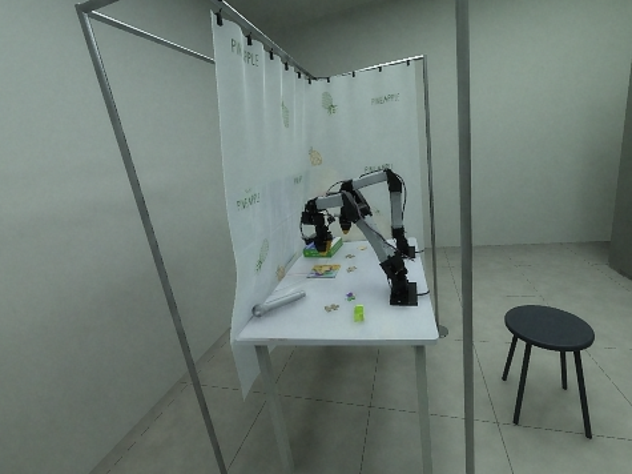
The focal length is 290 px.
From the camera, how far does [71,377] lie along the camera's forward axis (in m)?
1.424

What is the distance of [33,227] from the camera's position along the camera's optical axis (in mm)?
1302

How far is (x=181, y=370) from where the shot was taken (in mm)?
2044

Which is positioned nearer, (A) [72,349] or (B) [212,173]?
(A) [72,349]

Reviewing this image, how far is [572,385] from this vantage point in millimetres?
1473

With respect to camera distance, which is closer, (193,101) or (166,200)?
(166,200)

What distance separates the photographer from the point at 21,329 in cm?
126.0

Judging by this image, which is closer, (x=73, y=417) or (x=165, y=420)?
(x=73, y=417)

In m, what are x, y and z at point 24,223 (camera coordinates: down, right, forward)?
(-0.067, -1.235, 1.272)

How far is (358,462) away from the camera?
1.306 metres

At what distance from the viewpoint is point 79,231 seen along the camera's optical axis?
1.468m

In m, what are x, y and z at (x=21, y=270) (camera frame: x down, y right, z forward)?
(0.135, -1.229, 1.262)

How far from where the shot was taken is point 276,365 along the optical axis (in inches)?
78.43

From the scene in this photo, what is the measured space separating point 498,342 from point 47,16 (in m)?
3.021

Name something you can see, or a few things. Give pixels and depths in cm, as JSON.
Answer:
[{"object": "stool", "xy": [520, 321], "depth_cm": 131.1}]

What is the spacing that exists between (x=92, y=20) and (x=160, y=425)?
2243 millimetres

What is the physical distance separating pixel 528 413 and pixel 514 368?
11.84 inches

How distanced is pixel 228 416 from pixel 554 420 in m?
1.632
